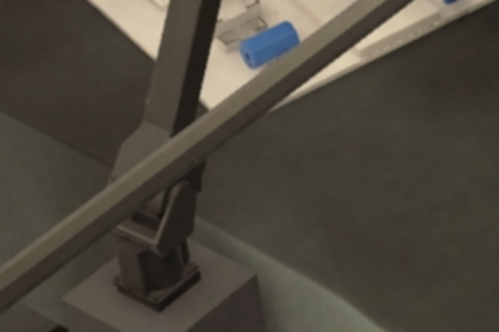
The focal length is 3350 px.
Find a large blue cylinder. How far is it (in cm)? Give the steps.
Pixel: (281, 45)
Endpoints: (243, 58), (297, 31)
Size in the image = √((297 - 243)² + (58 - 31)²) = 60 px
True size ≈ 6.5 cm
Distance from the camera = focal length × true size / size in the image = 3350 × 6.5 / 60 = 362.9 cm
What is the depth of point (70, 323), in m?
3.38
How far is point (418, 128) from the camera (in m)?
3.52
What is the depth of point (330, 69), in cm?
360.8
